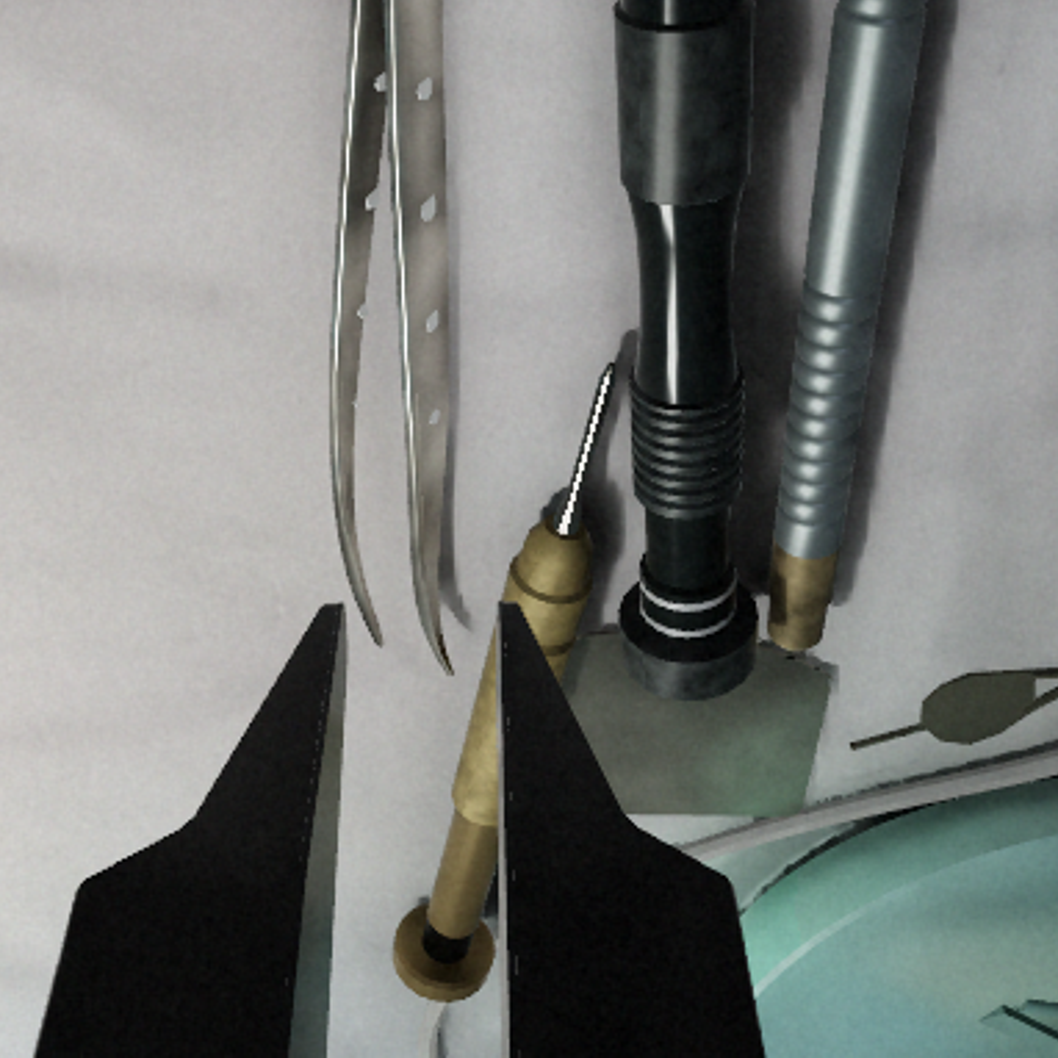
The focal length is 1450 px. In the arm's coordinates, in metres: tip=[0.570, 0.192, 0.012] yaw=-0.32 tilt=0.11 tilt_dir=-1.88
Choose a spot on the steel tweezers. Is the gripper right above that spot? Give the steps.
Steel tweezers: at (414, 40)
Going straight down, the gripper lands at: (429, 266)
Gap right in the picture ≈ -0.001 m
Gap up in the picture ≈ 0.025 m
Picture right, in the arm's axes = (cos(yaw), sin(yaw)) = (cos(-0.32), sin(-0.32)) = (0.949, -0.315)
Picture up, in the arm's axes = (-sin(yaw), cos(yaw)) = (0.315, 0.949)
Move = gap right × picture right + gap up × picture up = -0.001 × (0.949, -0.315) + 0.025 × (0.315, 0.949) = (0.007, 0.024) m
New position = tip + move = (0.570, 0.192) + (0.007, 0.024) = (0.577, 0.216) m
Length of the move = √(0.007² + 0.024²) = 0.025 m
Lined up (within 0.02 m)? 0.025 ≥ 0.02, so no
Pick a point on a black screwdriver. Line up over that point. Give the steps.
Black screwdriver: at (696, 433)
Going straight down, the gripper lands at: (429, 266)
Gap right in the picture ≈ 0.028 m
Gap up in the picture ≈ -0.016 m
Picture right, in the arm's axes = (cos(yaw), sin(yaw)) = (cos(-0.32), sin(-0.32)) = (0.949, -0.315)
Picture up, in the arm's axes = (-sin(yaw), cos(yaw)) = (0.315, 0.949)
Move = gap right × picture right + gap up × picture up = 0.028 × (0.949, -0.315) + (-0.016) × (0.315, 0.949) = (0.022, -0.024) m
New position = tip + move = (0.570, 0.192) + (0.022, -0.024) = (0.592, 0.168) m
Length of the move = √(0.022² + (-0.024)²) = 0.033 m
Lined up before the move (within 0.02 m)? 0.033 ≥ 0.02, so no
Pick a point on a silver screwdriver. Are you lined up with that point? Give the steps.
Silver screwdriver: at (812, 450)
Going straight down, the gripper lands at: (429, 266)
Gap right in the picture ≈ 0.042 m
Gap up in the picture ≈ -0.023 m
Picture right, in the arm's axes = (cos(yaw), sin(yaw)) = (cos(-0.32), sin(-0.32)) = (0.949, -0.315)
Picture up, in the arm's axes = (-sin(yaw), cos(yaw)) = (0.315, 0.949)
Move = gap right × picture right + gap up × picture up = 0.042 × (0.949, -0.315) + (-0.023) × (0.315, 0.949) = (0.033, -0.035) m
New position = tip + move = (0.570, 0.192) + (0.033, -0.035) = (0.603, 0.157) m
Length of the move = √(0.033² + (-0.035)²) = 0.048 m
Lined up (within 0.02 m)? 0.048 ≥ 0.02, so no
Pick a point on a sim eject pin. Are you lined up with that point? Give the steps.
Sim eject pin: at (1003, 699)
Going straight down, the gripper lands at: (429, 266)
Gap right in the picture ≈ 0.079 m
Gap up in the picture ≈ -0.073 m
Picture right, in the arm's axes = (cos(yaw), sin(yaw)) = (cos(-0.32), sin(-0.32)) = (0.949, -0.315)
Picture up, in the arm's axes = (-sin(yaw), cos(yaw)) = (0.315, 0.949)
Move = gap right × picture right + gap up × picture up = 0.079 × (0.949, -0.315) + (-0.073) × (0.315, 0.949) = (0.052, -0.094) m
New position = tip + move = (0.570, 0.192) + (0.052, -0.094) = (0.622, 0.098) m
Length of the move = √(0.052² + (-0.094)²) = 0.107 m
Lined up (within 0.02 m)? 0.107 ≥ 0.02, so no
